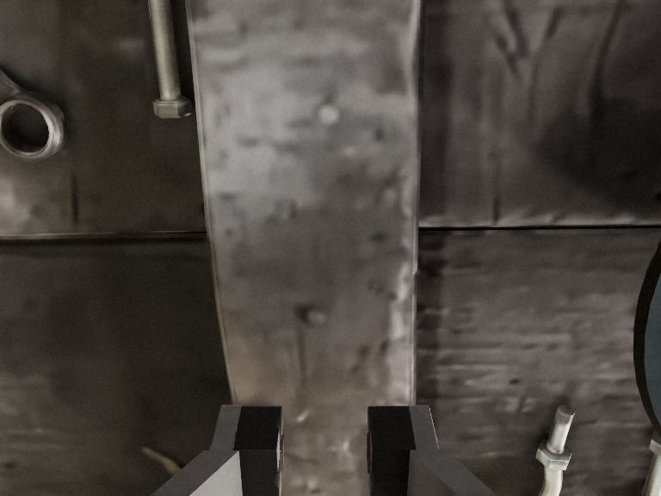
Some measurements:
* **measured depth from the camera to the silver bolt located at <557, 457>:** 25.6 centimeters
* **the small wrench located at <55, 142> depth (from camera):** 21.1 centimeters
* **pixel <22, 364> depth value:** 25.8 centimeters
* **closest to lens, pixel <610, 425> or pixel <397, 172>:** pixel <397, 172>
